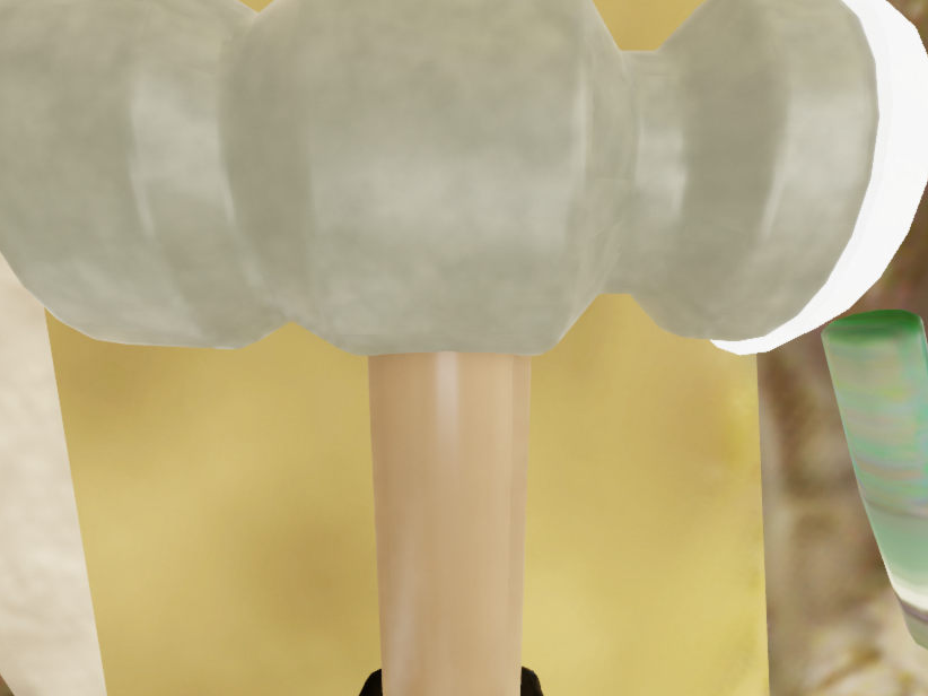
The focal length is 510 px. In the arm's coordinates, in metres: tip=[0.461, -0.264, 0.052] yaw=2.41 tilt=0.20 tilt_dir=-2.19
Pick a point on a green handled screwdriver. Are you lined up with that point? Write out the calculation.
Green handled screwdriver: pixel (902, 389)
Where the gripper would land: (452, 625)
Offset right in the image ≈ 0.096 m
Offset up in the image ≈ 0.046 m
Image right, in the arm's axes = (cos(yaw), sin(yaw)) = (cos(2.41), sin(2.41)) = (-0.744, 0.668)
Image up, in the arm's axes = (-sin(yaw), cos(yaw)) = (-0.668, -0.744)
Move = offset right · image right + offset up · image up = 0.096 · (-0.744, 0.668) + 0.046 · (-0.668, -0.744) = (-0.102, 0.030) m
Target = tip + move = (0.461, -0.264) + (-0.102, 0.030) = (0.359, -0.234) m
Distance to move = √((-0.102)² + 0.030²) = 0.106 m
Lined up (within 0.02 m)? 0.106 ≥ 0.02, so no
